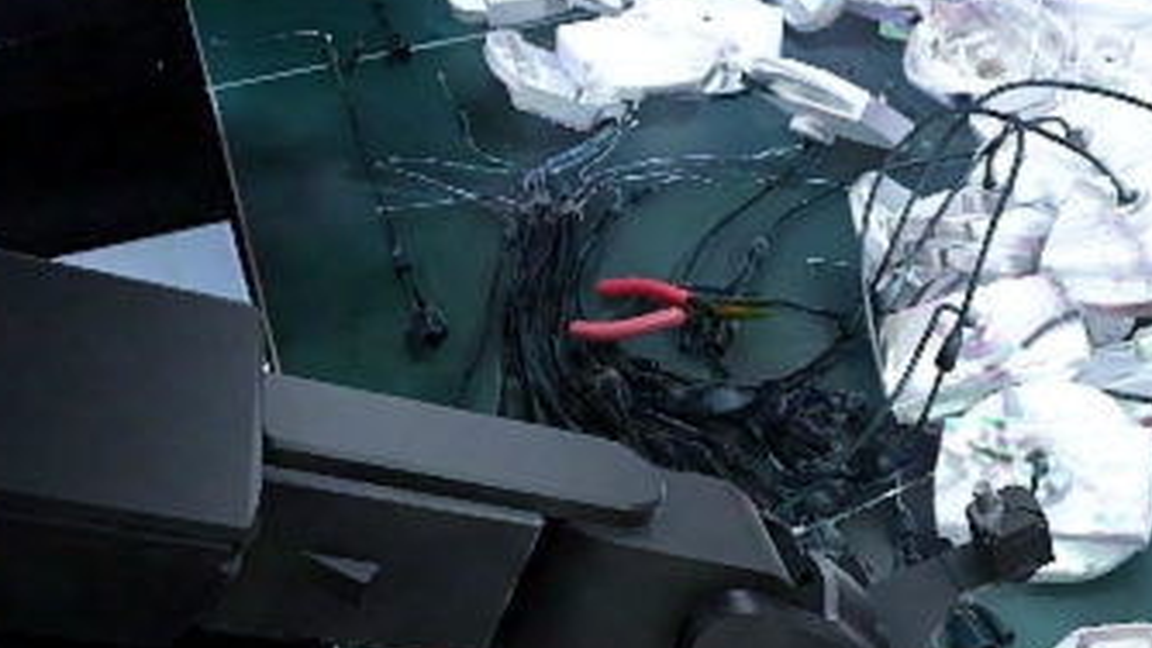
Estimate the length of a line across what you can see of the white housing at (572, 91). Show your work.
Physical size: about 10.5 cm
Opposite edges: (483, 53), (623, 113)
Size in the image = sqrt((623 - 483)^2 + (113 - 53)^2) = 152 px
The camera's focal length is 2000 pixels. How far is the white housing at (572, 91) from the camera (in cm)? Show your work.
Distance = focal length * physical size / size in the image = 2000 * 10.5 / 152 = 138.2 cm
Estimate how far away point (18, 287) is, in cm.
57.6
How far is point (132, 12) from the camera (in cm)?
213.7
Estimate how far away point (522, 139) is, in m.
1.407
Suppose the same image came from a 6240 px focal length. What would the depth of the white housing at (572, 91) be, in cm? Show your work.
Distance = focal length * physical size / size in the image = 6240 * 10.5 / 152 = 431.1 cm
